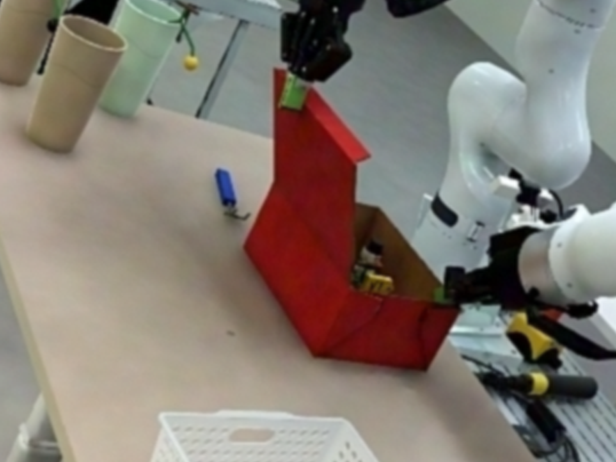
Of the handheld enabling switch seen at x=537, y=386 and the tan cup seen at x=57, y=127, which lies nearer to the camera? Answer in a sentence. The tan cup is nearer.
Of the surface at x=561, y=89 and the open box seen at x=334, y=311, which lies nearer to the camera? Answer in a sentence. The open box seen at x=334, y=311 is nearer.
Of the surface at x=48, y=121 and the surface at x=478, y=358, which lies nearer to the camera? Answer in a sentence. The surface at x=48, y=121 is nearer.
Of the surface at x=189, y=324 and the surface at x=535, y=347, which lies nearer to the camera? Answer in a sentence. The surface at x=189, y=324 is nearer.
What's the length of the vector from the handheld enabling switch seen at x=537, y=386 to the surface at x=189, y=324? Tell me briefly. Estimated: 0.76 m.
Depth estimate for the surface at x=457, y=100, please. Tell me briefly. Somewhere near 1.98 m.
